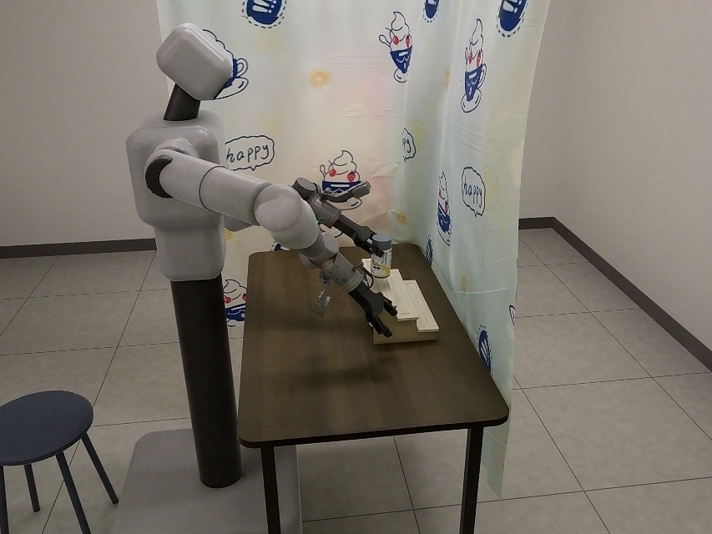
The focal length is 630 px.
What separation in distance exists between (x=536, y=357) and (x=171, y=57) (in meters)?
2.19

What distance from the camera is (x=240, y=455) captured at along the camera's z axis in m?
1.89

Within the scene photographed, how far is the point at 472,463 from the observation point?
1.50 m

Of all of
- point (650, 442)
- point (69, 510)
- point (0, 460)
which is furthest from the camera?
point (650, 442)

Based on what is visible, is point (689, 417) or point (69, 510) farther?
point (689, 417)

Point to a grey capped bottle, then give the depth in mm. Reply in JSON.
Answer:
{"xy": [380, 264], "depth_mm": 1668}

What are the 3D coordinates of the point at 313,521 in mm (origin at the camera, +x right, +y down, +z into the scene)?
(-140, 832, 2079)

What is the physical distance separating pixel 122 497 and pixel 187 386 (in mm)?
411

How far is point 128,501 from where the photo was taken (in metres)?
1.82

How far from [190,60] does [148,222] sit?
371 millimetres

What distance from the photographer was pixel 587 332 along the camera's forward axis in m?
3.14

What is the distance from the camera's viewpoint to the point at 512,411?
2582mm

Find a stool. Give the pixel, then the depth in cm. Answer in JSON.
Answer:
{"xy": [29, 429], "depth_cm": 180.9}

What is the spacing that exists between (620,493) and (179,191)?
181.9 cm

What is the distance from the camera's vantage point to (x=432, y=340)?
168.8 cm

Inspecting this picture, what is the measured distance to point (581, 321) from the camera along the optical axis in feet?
10.63

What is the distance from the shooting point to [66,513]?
2123 millimetres

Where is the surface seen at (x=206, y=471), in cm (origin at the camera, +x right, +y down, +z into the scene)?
(-43.3, 59.1, 184.3)

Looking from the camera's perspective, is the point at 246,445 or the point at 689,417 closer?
the point at 246,445
